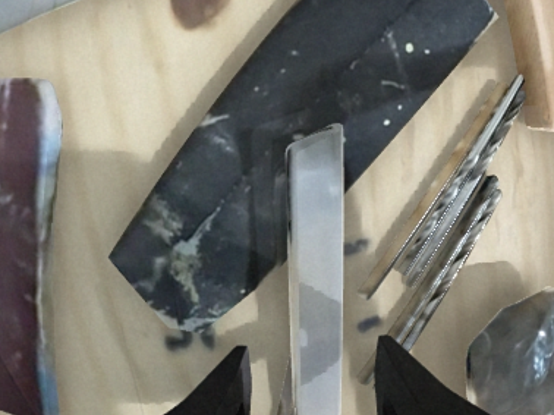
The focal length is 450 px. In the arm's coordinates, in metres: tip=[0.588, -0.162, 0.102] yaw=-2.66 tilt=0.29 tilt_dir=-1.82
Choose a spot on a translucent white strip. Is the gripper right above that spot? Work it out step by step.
Translucent white strip: at (315, 257)
Where the gripper would land: (310, 352)
Error right in the image ≈ 0.001 m
Error up in the image ≈ 0.026 m
Image right, in the arm's axes = (cos(yaw), sin(yaw)) = (cos(-2.66), sin(-2.66)) = (-0.886, -0.463)
Image up, in the arm's axes = (-sin(yaw), cos(yaw)) = (0.463, -0.886)
Move = error right · image right + error up · image up = 0.001 · (-0.886, -0.463) + 0.026 · (0.463, -0.886) = (0.011, -0.023) m
New position = tip + move = (0.588, -0.162) + (0.011, -0.023) = (0.599, -0.185) m
Length of the move = √(0.011² + (-0.023)²) = 0.025 m
Lined up (within 0.02 m)? 0.025 ≥ 0.02, so no
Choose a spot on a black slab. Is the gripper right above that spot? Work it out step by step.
Black slab: at (340, 32)
Where the gripper would land: (310, 352)
Error right in the image ≈ 0.009 m
Error up in the image ≈ 0.080 m
Image right, in the arm's axes = (cos(yaw), sin(yaw)) = (cos(-2.66), sin(-2.66)) = (-0.886, -0.463)
Image up, in the arm's axes = (-sin(yaw), cos(yaw)) = (0.463, -0.886)
Move = error right · image right + error up · image up = 0.009 · (-0.886, -0.463) + 0.080 · (0.463, -0.886) = (0.029, -0.075) m
New position = tip + move = (0.588, -0.162) + (0.029, -0.075) = (0.617, -0.237) m
Length of the move = √(0.029² + (-0.075)²) = 0.080 m
Lined up (within 0.02 m)? 0.080 ≥ 0.02, so no
